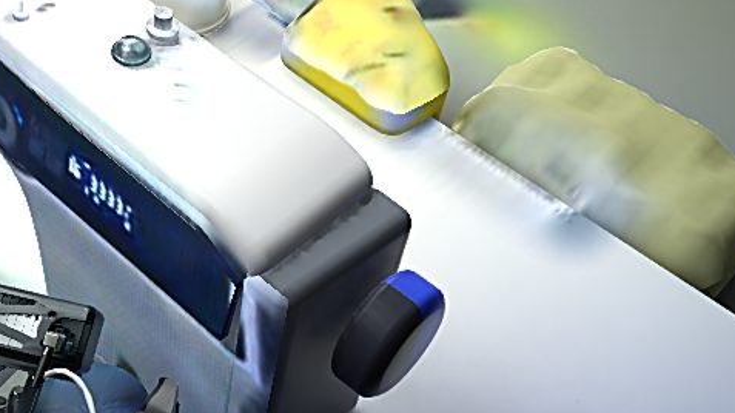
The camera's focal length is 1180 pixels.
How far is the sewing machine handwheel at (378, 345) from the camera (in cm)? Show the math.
Physical size ≈ 7.2 cm
Edge pixels: (348, 386), (427, 280)
Size in the image = √((427 − 348)² + (386 − 280)²) = 132 px
Distance from the camera = focal length × physical size / size in the image = 1180 × 7.2 / 132 = 64.4 cm
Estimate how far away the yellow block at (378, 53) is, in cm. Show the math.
Physical size ≈ 14.3 cm
Edge pixels: (309, 4), (445, 101)
Size in the image = √((445 − 309)² + (101 − 4)²) = 167 px
Distance from the camera = focal length × physical size / size in the image = 1180 × 14.3 / 167 = 101.0 cm
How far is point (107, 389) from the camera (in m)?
0.71
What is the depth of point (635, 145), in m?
0.97
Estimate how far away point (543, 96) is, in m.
0.99
